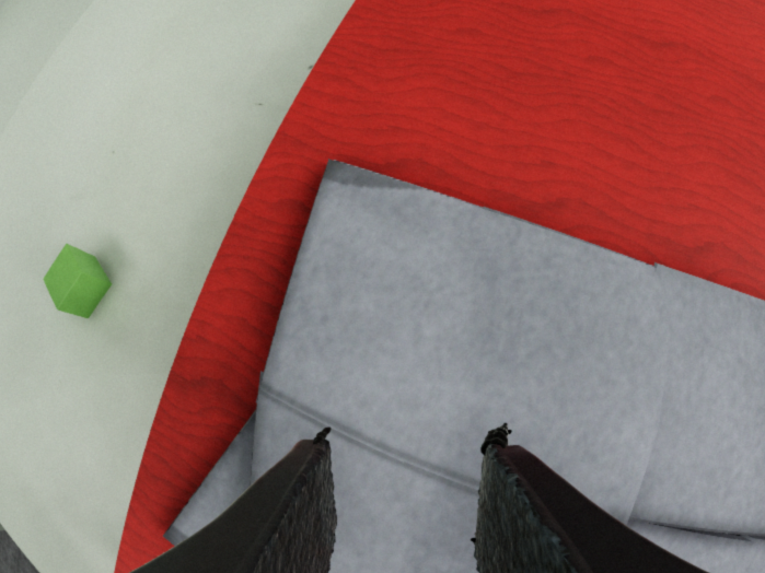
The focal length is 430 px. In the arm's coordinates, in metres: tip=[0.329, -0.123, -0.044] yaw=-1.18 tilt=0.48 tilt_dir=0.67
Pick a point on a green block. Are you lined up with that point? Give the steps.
Green block: pixel (73, 280)
Going straight down, the gripper lands at: (430, 443)
Error right in the image ≈ -0.238 m
Error up in the image ≈ 0.071 m
Image right, in the arm's axes = (cos(yaw), sin(yaw)) = (cos(-1.18), sin(-1.18)) = (0.381, -0.925)
Image up, in the arm's axes = (-sin(yaw), cos(yaw)) = (0.925, 0.381)
Move = error right × image right + error up × image up = -0.238 × (0.381, -0.925) + 0.071 × (0.925, 0.381) = (-0.025, 0.247) m
Target = tip + move = (0.329, -0.123) + (-0.025, 0.247) = (0.304, 0.124) m
Length of the move = √((-0.025)² + 0.247²) = 0.248 m
Lined up (within 0.02 m)? 0.248 ≥ 0.02, so no
